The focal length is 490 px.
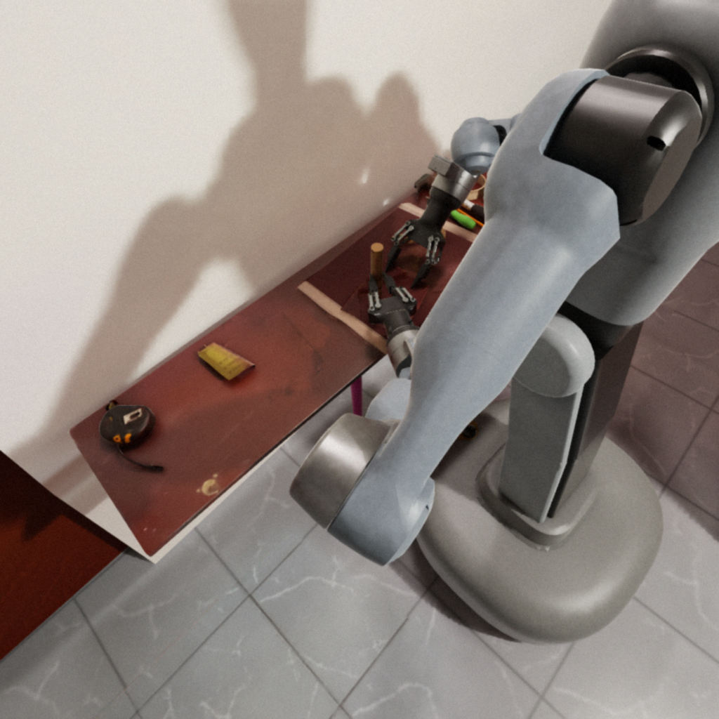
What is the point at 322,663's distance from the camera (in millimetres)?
1226

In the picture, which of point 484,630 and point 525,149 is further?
point 484,630

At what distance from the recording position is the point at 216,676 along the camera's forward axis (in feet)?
3.991

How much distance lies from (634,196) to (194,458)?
2.398 feet

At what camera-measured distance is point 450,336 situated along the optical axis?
1.247 ft

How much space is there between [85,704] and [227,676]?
347 millimetres

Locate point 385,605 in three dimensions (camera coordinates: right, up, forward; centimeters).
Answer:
(7.0, -65.9, 130.0)

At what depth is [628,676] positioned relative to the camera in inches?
46.90

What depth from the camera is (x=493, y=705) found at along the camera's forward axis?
45.89 inches

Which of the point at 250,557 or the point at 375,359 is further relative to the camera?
the point at 250,557

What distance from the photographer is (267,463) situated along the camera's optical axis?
1554 mm

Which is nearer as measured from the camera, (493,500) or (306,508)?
(306,508)

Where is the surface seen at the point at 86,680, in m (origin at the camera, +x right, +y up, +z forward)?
(-0.685, -0.805, 1.220)

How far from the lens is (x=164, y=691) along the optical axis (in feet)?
3.942

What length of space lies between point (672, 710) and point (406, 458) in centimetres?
128.4

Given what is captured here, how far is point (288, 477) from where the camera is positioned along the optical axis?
1.524 meters

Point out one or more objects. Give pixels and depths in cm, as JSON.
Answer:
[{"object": "curled yellow sandpaper", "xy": [212, 355], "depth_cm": 92.6}]

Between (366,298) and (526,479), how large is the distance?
0.501 metres
